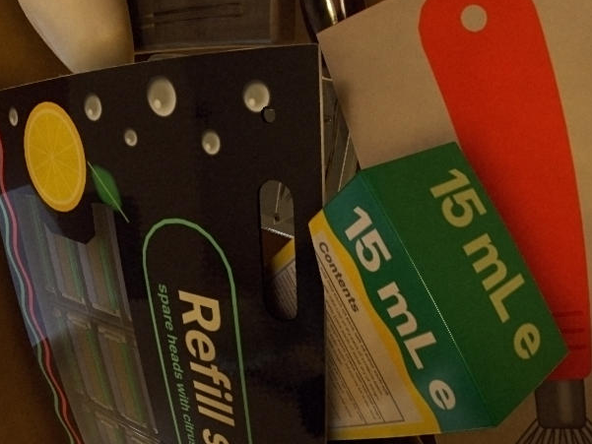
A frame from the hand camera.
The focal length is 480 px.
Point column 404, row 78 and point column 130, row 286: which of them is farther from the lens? Point column 130, row 286
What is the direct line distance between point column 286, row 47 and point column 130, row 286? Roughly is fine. 8 centimetres
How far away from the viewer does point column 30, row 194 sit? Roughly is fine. 14 centimetres
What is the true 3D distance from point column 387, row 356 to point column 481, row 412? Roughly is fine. 2 centimetres
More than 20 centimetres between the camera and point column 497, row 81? Nope
